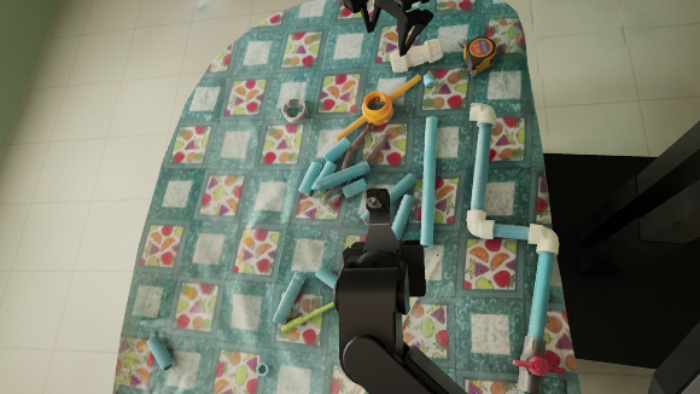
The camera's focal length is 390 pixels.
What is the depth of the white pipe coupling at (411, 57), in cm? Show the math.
Real size ~ 10.2 cm
Edges: (391, 64), (442, 47)
Size in pixels = sqrt((442 - 391)**2 + (64 - 47)**2) = 54 px
Depth = focal length * real size / size in pixels = 390 * 10.2 / 54 = 73.7 cm
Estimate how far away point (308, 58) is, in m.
0.834
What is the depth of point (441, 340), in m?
0.622
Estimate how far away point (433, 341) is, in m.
0.623
